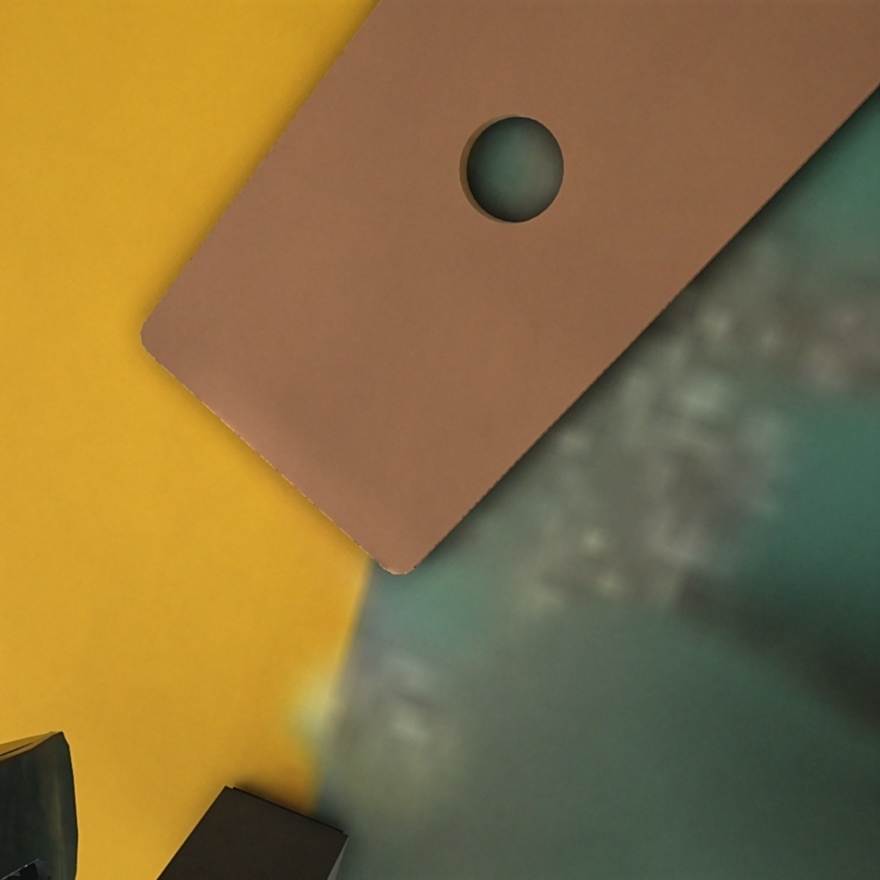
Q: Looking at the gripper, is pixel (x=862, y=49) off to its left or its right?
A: right
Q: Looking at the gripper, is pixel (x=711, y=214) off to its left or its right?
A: right
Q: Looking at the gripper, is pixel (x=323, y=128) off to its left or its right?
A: left
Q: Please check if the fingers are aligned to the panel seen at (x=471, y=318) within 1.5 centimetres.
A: no
